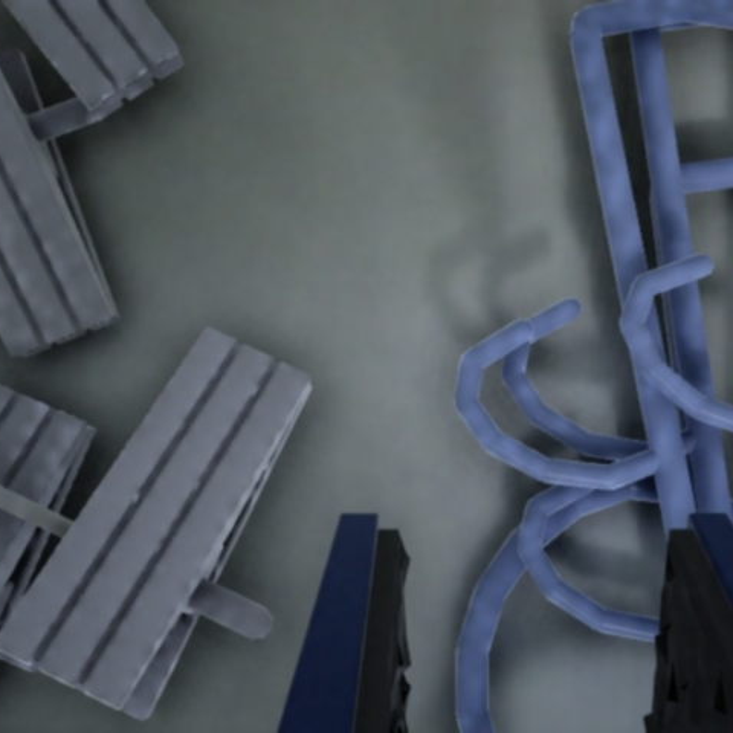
- claw alignment to the surface at (x=107, y=697) (cm): left 5.0; down 2.2
- L/R of the light grey clip assembly seen at (x=115, y=626) w.r.t. gripper: left
- the blue hanger seen at (x=509, y=565) camera distance (cm): 15.7
- forward gap from the gripper tips along the approach axis to the light grey clip assembly seen at (x=115, y=626) (cm): 2.4
